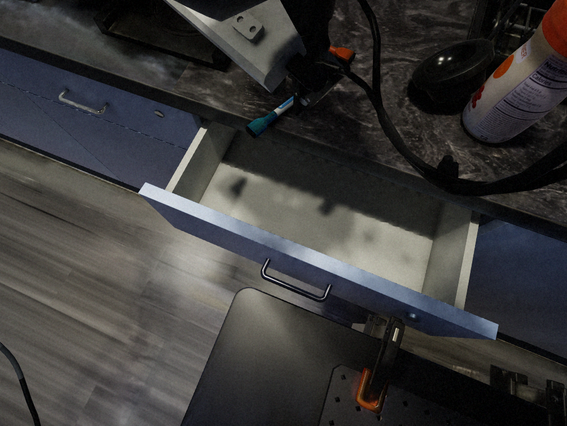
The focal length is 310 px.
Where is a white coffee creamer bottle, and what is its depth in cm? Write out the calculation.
Position in the image: (531, 78)
Edges: (502, 63), (551, 109)
Span in the image = sqrt((551 - 502)^2 + (109 - 63)^2) = 67 px
True span ≈ 7.2 cm
Depth = focal length * true span / span in the image = 310 * 7.2 / 67 = 33.3 cm
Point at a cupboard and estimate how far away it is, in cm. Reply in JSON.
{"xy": [161, 161], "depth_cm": 79.0}
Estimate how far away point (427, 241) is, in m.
0.546
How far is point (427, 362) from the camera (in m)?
0.397
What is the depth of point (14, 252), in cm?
124.7
